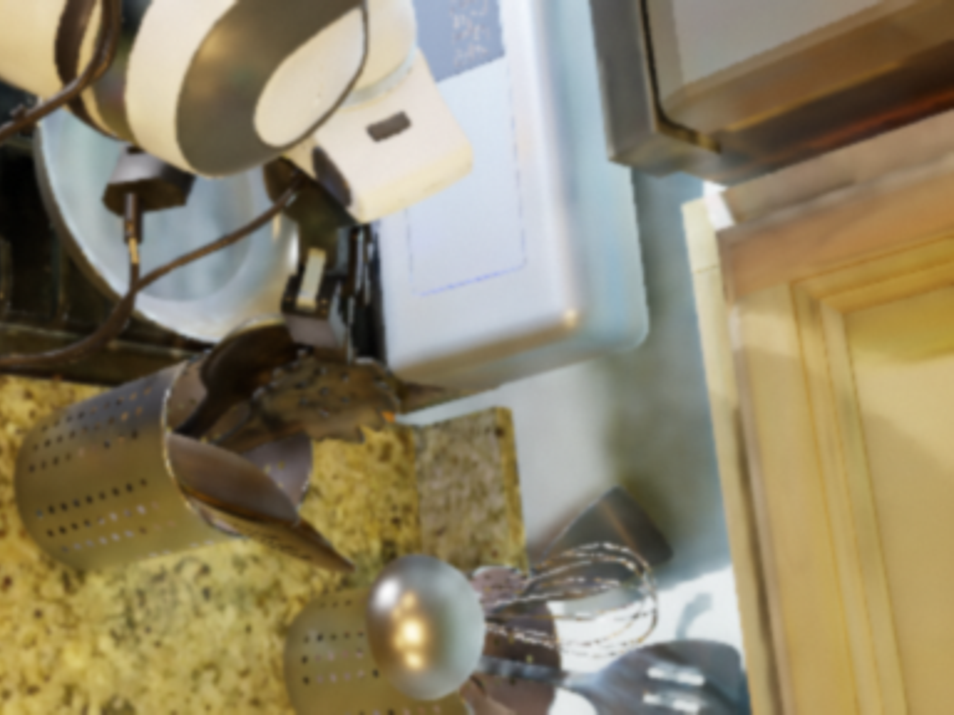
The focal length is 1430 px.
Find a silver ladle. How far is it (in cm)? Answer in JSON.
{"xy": [411, 592], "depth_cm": 89.2}
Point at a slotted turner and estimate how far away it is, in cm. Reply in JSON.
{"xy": [632, 679], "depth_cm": 102.3}
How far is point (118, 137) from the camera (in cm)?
62.4
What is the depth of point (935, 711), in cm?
59.7
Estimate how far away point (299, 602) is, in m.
1.130
